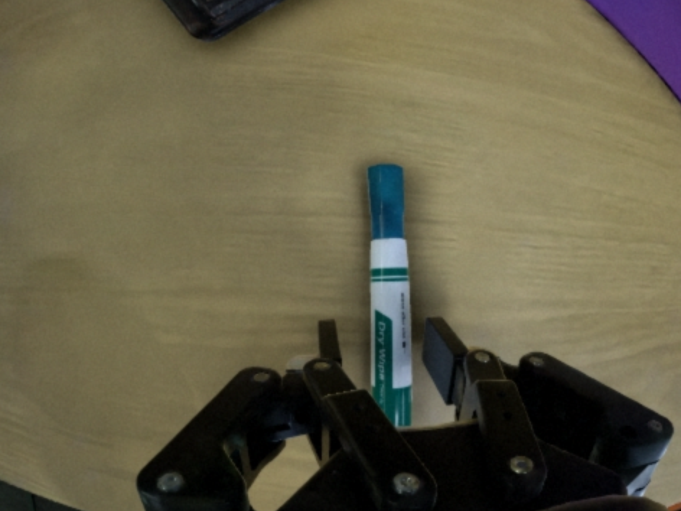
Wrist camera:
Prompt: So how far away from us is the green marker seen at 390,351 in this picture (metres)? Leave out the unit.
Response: 0.169

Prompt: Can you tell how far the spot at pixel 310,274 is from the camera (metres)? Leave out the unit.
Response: 0.188

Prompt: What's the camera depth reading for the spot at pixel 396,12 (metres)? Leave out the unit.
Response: 0.199

